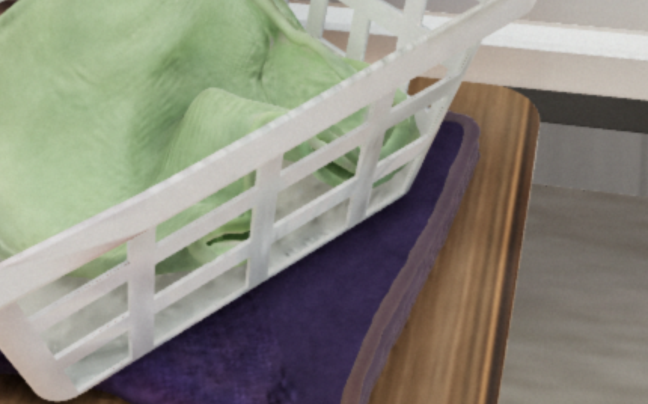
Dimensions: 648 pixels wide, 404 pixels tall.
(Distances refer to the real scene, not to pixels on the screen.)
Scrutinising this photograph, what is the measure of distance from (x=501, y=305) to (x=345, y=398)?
0.173 feet

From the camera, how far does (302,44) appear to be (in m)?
0.303

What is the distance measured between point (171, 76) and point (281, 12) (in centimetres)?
3.3

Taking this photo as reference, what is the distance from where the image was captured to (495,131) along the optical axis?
0.335 meters

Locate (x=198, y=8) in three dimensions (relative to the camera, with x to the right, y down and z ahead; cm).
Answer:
(-3.1, -4.8, 29.6)

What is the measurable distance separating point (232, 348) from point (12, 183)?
6.4cm

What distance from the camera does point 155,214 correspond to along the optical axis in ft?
0.699

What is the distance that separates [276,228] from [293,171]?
1.9 cm

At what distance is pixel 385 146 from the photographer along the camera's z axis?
29.5 cm

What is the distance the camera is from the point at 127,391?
0.863ft

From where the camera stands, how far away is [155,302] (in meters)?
0.250

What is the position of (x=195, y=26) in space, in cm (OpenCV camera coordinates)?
(-3.2, -4.4, 29.7)

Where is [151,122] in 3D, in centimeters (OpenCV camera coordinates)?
(-4.3, -2.0, 29.6)

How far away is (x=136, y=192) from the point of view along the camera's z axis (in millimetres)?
289

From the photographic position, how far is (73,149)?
0.285 m

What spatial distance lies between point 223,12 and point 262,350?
0.088 metres

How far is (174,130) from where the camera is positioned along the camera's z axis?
30.0cm
